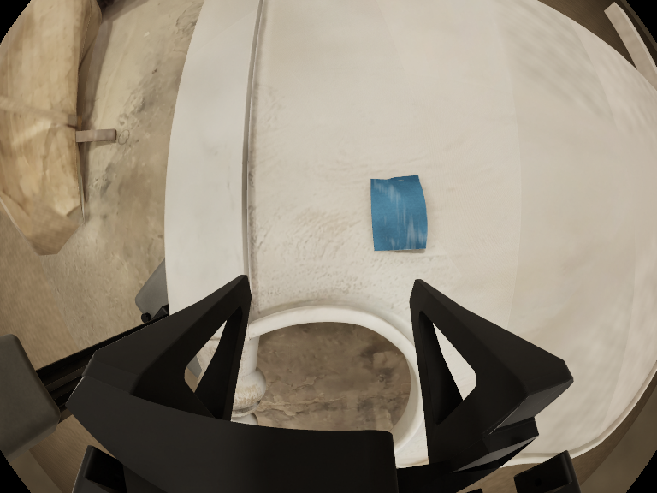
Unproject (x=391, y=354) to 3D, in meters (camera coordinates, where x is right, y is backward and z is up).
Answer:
(0.281, -1.100, -0.483)

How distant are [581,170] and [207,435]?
48.3 centimetres

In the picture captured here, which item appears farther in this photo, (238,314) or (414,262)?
(414,262)

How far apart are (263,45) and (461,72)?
0.255 metres

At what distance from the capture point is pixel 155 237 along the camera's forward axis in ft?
3.587

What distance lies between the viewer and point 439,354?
96mm

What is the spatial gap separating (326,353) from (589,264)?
1030 millimetres

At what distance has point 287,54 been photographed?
261 millimetres

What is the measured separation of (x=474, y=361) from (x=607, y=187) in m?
0.489

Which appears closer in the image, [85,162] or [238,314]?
[238,314]

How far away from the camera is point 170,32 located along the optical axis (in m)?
1.082

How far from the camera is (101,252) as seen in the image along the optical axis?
1.093 m

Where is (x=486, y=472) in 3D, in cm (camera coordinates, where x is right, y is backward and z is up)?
(5.5, -5.7, -7.9)

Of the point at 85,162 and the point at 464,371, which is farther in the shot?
the point at 85,162

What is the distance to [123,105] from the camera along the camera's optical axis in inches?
42.76

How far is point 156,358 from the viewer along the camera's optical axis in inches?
1.90

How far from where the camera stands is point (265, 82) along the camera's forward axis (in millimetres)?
261

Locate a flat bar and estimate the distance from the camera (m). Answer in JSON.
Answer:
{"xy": [87, 138], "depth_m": 0.988}

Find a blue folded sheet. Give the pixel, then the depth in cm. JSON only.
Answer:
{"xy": [397, 203], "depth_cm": 24.9}
